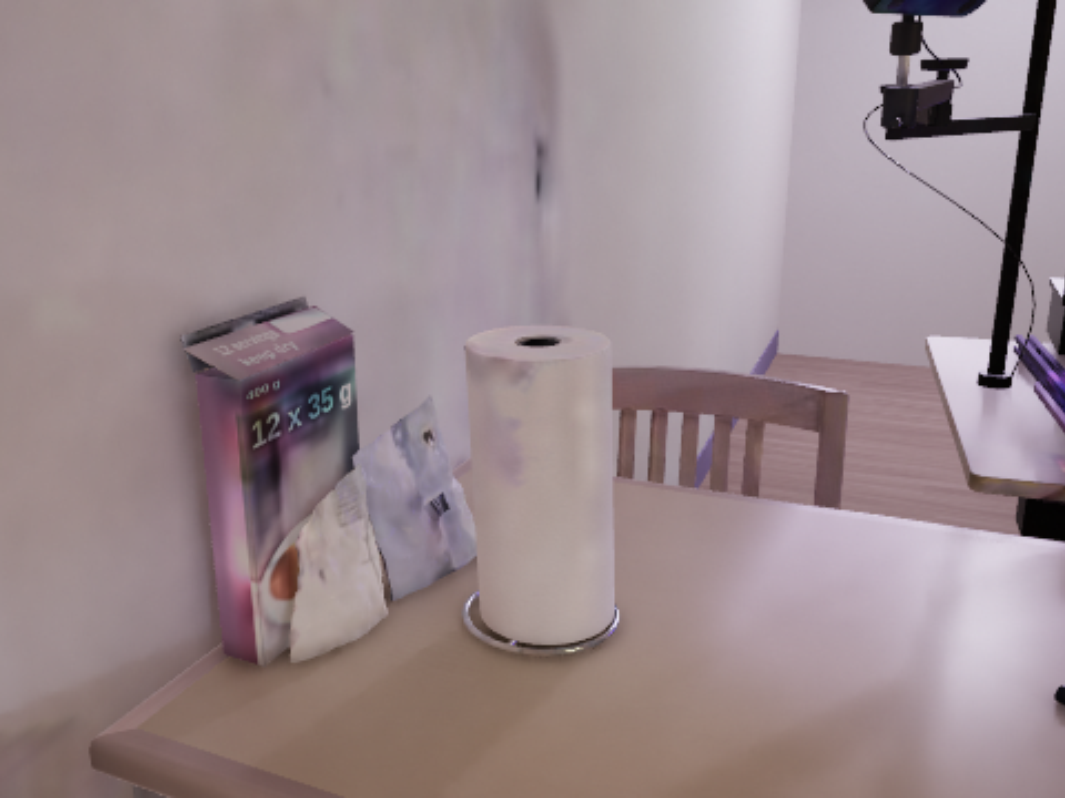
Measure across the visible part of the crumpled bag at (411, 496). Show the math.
True size ~ 17.6 cm
Edges: (389, 430), (439, 580)
Apparent size = sqrt((439 - 389)**2 + (580 - 430)**2) = 158 px
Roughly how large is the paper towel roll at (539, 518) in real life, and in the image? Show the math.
True size ~ 29.8 cm
Edges: (537, 326), (541, 644)
Apparent size = sqrt((541 - 537)**2 + (644 - 326)**2) = 318 px
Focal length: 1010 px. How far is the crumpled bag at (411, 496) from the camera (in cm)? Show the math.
Depth = focal length * true size / apparent size = 1010 * 17.6 / 158 = 112.5 cm
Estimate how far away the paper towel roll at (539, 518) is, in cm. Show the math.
Depth = focal length * true size / apparent size = 1010 * 29.8 / 318 = 94.6 cm
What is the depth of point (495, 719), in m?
0.850
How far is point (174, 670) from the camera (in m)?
0.933
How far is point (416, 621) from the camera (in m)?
1.011
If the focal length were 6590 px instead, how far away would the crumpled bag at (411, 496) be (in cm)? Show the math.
Depth = focal length * true size / apparent size = 6590 * 17.6 / 158 = 734.1 cm
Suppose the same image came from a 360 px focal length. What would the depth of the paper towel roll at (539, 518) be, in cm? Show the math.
Depth = focal length * true size / apparent size = 360 * 29.8 / 318 = 33.7 cm
